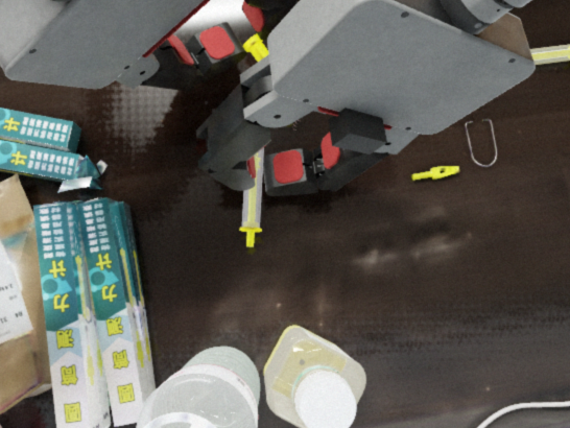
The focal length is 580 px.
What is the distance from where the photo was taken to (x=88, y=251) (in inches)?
22.89

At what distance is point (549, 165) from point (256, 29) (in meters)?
0.37

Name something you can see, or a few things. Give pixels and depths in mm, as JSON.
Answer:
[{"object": "packed box", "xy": [118, 363], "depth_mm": 568}, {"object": "white cord", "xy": [492, 418], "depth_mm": 630}]

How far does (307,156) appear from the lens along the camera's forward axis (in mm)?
606

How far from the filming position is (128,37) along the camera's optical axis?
0.45 metres

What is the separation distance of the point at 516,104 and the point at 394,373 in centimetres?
34.1

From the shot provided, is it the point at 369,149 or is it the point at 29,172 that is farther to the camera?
the point at 29,172

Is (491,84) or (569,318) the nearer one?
(491,84)

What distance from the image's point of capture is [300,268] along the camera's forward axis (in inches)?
25.55

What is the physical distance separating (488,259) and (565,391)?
0.17 m

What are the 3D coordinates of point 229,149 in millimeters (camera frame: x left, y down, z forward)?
(48, -56, 506)

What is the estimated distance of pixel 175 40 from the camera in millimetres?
576

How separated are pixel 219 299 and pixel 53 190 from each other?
22.1cm

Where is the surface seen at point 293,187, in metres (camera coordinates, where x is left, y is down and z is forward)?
(-0.009, -0.027, 0.602)

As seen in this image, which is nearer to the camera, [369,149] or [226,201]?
[369,149]

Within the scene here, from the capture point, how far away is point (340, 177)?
58.9 centimetres

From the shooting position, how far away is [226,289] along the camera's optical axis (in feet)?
2.11

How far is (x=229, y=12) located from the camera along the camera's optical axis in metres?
0.69
